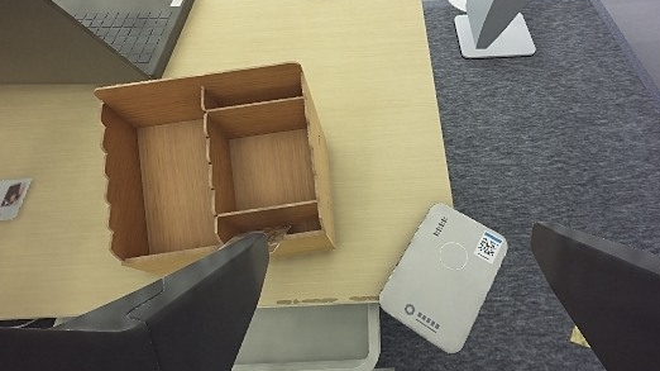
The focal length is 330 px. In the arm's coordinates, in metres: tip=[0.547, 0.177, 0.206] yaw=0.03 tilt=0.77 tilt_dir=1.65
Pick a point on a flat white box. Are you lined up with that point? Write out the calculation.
Flat white box: at (462, 281)
Going straight down, the gripper lands at: (395, 304)
Offset right in the image: about 0.065 m
Offset up in the image: about 0.017 m
Image right, in the arm's axes = (cos(yaw), sin(yaw)) = (cos(0.03), sin(0.03)) = (1.000, 0.030)
Image up, in the arm's axes = (-sin(yaw), cos(yaw)) = (-0.030, 1.000)
Move = offset right * image right + offset up * image up = 0.065 * (1.000, 0.030) + 0.017 * (-0.030, 1.000) = (0.064, 0.019) m
New position = tip + move = (0.547, 0.177) + (0.064, 0.019) = (0.611, 0.196) m
Distance to move = sqrt(0.064^2 + 0.019^2) = 0.067 m
Lined up (within 0.02 m)? 0.067 >= 0.02, so no
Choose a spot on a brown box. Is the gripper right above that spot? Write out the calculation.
Brown box: at (161, 190)
Going straight down, the gripper lands at: (395, 304)
Offset right in the image: about -0.234 m
Offset up in the image: about 0.119 m
Image right, in the arm's axes = (cos(yaw), sin(yaw)) = (cos(0.03), sin(0.03)) = (1.000, 0.030)
Image up, in the arm's axes = (-sin(yaw), cos(yaw)) = (-0.030, 1.000)
Move = offset right * image right + offset up * image up = -0.234 * (1.000, 0.030) + 0.119 * (-0.030, 1.000) = (-0.238, 0.112) m
New position = tip + move = (0.547, 0.177) + (-0.238, 0.112) = (0.309, 0.289) m
Distance to move = sqrt((-0.238)^2 + 0.112^2) = 0.263 m
Lined up (within 0.02 m)? 0.263 >= 0.02, so no
